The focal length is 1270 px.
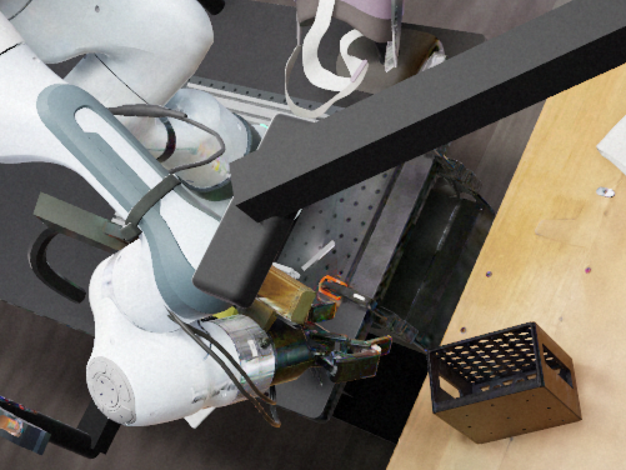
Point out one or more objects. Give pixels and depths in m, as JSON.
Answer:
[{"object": "black box", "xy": [531, 396], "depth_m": 1.396}]

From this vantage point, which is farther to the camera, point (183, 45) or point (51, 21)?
point (183, 45)

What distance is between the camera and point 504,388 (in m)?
1.392

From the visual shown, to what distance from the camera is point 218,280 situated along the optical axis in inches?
29.52

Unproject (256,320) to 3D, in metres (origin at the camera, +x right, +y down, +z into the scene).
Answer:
(-0.057, 0.087, 1.295)

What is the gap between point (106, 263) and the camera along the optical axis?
1252 mm

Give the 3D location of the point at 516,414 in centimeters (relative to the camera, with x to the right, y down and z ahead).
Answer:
(23.3, 20.5, 144.2)

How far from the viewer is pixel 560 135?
5.411 ft

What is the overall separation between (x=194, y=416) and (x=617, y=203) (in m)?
0.655

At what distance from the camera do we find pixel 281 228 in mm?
754

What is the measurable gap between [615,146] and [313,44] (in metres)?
0.452

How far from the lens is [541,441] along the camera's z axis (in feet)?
4.885

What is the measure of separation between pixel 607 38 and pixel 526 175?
39.41 inches

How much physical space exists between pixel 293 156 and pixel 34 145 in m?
0.510

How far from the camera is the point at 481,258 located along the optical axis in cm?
163.3

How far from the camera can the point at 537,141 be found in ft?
5.454

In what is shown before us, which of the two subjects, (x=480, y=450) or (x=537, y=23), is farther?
(x=480, y=450)

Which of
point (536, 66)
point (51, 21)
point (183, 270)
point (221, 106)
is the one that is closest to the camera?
point (536, 66)
